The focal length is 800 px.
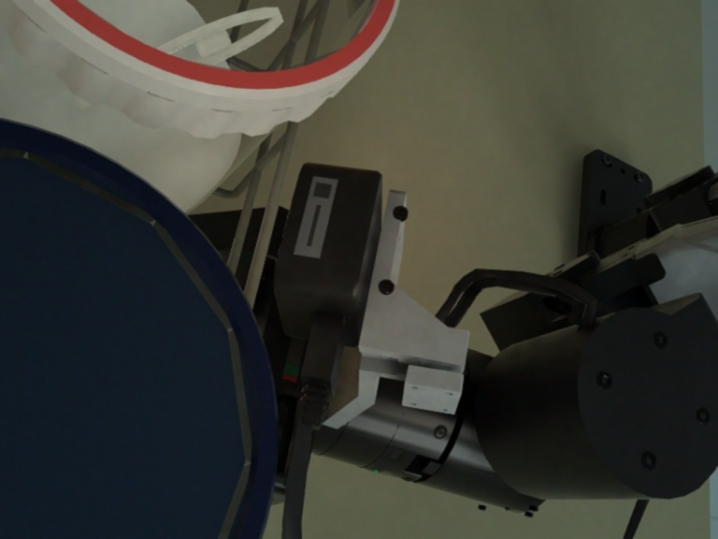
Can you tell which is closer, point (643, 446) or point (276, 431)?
point (276, 431)

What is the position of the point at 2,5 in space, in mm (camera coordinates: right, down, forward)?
(-58, -43, 130)

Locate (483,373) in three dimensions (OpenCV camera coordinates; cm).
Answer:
(4.4, 3.7, 28.3)

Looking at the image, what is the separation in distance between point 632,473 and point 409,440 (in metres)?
0.084

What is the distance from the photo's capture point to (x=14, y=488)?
0.334ft

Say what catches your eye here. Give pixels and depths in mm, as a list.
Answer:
- dark blue lid (21,154): 115 mm
- grey wire rack (290,137): 195 mm

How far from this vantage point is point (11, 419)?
0.341 feet

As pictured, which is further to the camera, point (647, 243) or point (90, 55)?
point (647, 243)

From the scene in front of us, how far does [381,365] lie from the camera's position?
226 millimetres

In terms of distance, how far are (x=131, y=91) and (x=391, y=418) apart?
0.580ft

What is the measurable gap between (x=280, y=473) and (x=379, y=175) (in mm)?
99

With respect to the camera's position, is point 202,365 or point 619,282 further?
point 619,282

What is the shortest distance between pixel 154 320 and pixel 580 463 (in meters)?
0.158

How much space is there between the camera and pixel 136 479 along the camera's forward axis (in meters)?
0.110

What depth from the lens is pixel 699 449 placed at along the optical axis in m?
0.239

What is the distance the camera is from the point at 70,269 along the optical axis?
114 millimetres

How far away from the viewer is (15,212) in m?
0.112

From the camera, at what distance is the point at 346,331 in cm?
22.8
